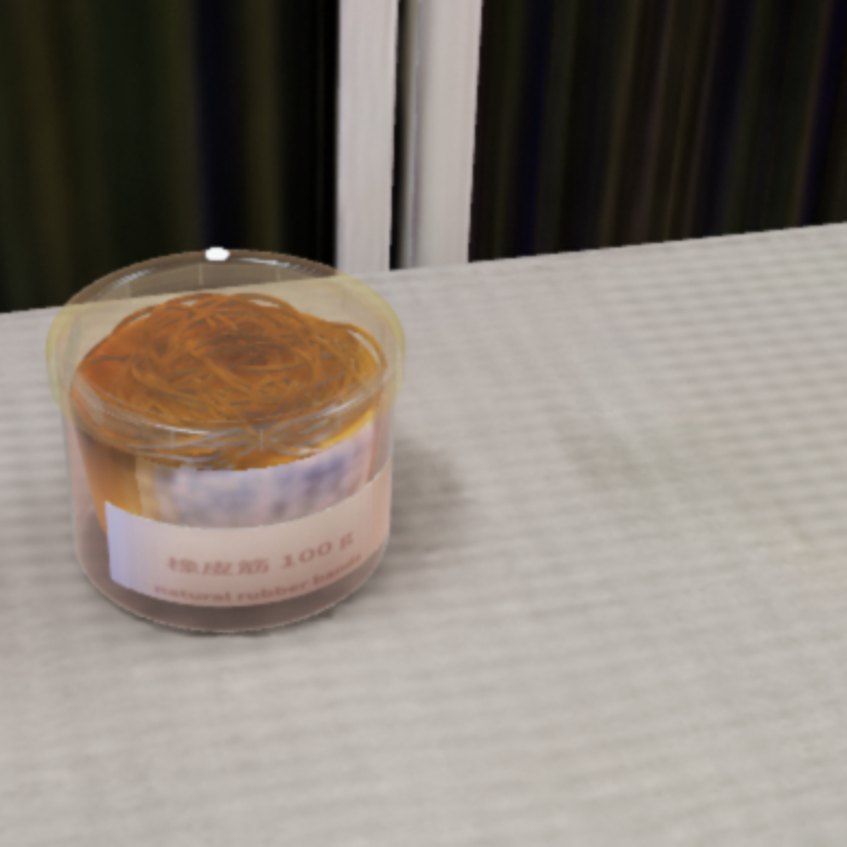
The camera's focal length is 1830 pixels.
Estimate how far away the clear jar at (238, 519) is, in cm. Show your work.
Real size ≈ 7.4 cm
Edge pixels: (72, 523), (389, 517)
Size in the image = √((389 - 72)² + (523 - 517)²) = 317 px
Depth = focal length · real size / size in the image = 1830 · 7.4 / 317 = 42.7 cm
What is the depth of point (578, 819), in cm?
39.4
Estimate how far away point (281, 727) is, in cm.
40.9
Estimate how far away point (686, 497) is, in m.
0.49
